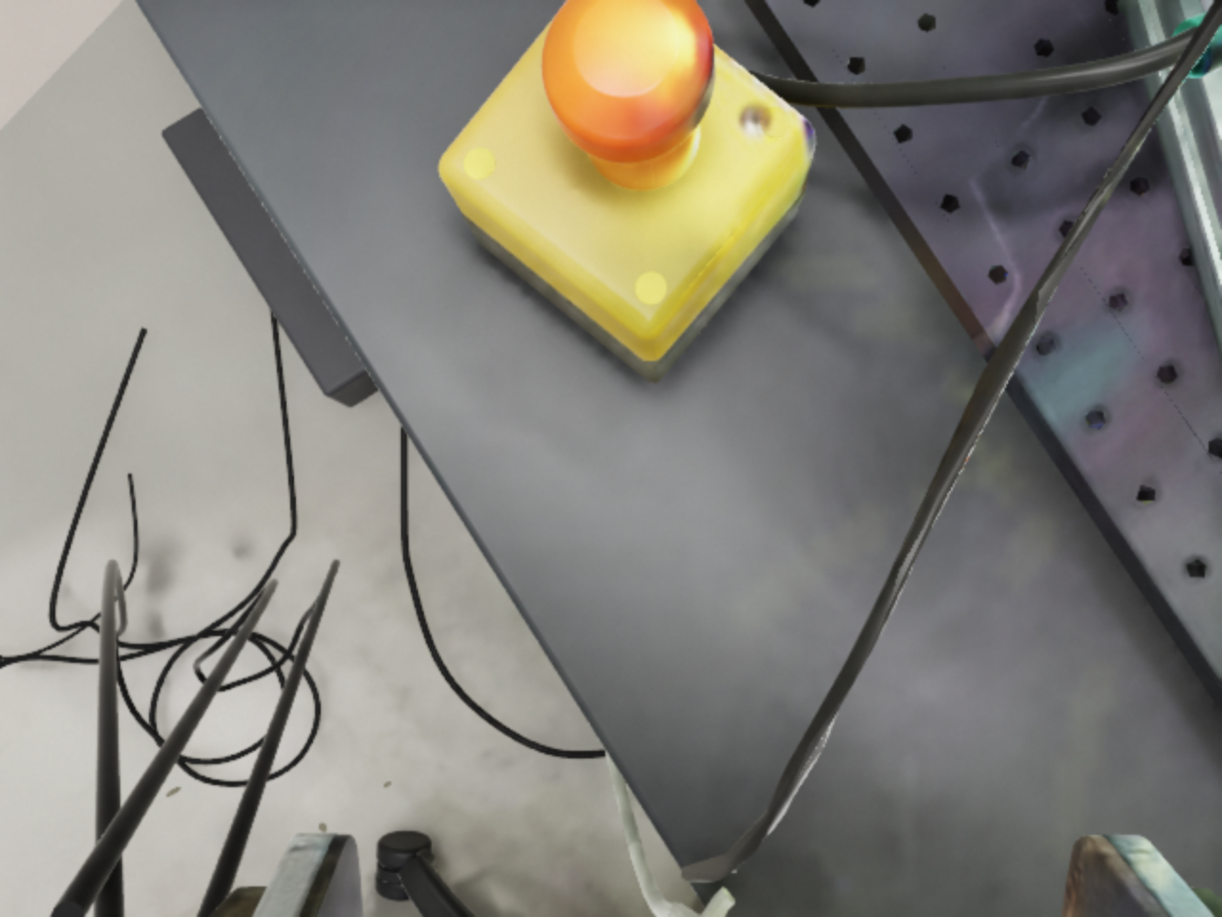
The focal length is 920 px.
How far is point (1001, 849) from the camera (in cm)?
26.6
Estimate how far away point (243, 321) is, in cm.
109.9
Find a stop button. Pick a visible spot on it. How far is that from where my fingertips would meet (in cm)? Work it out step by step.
Where the fingertips would meet: at (702, 824), depth ≈ 12.3 cm
Stop button: at (632, 159), depth ≈ 20.5 cm
Ahead = object depth - fingertip depth = 20.5 - 12.3 = 8.2 cm
Right of the fingertips ≈ -0.7 cm
Down from the fingertips ≈ -11.6 cm
Distance = sqrt(ahead^2 + right^2 + down^2) = sqrt(8.2^2 + (-0.7)^2 + (-11.6)^2) = 14.2 cm
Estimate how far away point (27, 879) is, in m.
1.041
